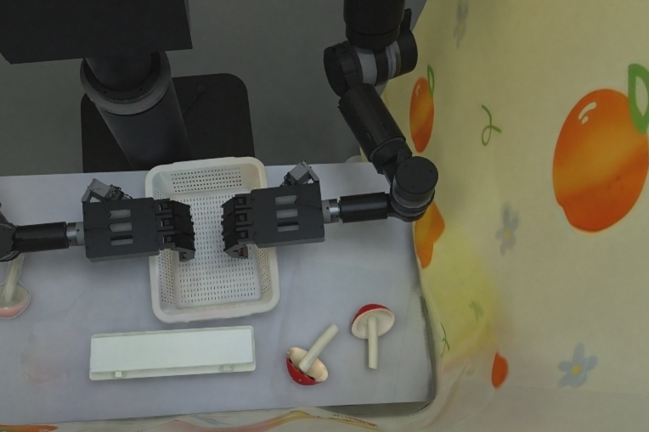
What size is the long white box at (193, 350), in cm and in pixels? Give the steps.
Actual span ≈ 33.9 cm
Edge pixels: (90, 357), (254, 347)
Span in pixels = √((254 - 90)² + (357 - 347)²) = 164 px
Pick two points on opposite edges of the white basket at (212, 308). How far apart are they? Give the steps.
Actual span ≈ 35.6 cm
Edge pixels: (201, 159), (218, 319)
Span in pixels = √((218 - 201)² + (319 - 159)²) = 161 px
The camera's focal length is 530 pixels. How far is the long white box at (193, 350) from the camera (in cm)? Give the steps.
Depth = focal length · actual span / span in pixels = 530 · 33.9 / 164 = 109.6 cm
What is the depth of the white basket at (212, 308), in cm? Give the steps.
Depth = focal length · actual span / span in pixels = 530 · 35.6 / 161 = 117.2 cm
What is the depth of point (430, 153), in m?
1.124
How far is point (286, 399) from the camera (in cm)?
116.3
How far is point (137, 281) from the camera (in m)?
1.213
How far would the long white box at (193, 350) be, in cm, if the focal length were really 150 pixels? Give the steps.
Depth = focal length · actual span / span in pixels = 150 · 33.9 / 164 = 31.0 cm
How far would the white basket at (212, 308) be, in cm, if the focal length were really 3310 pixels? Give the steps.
Depth = focal length · actual span / span in pixels = 3310 · 35.6 / 161 = 731.9 cm
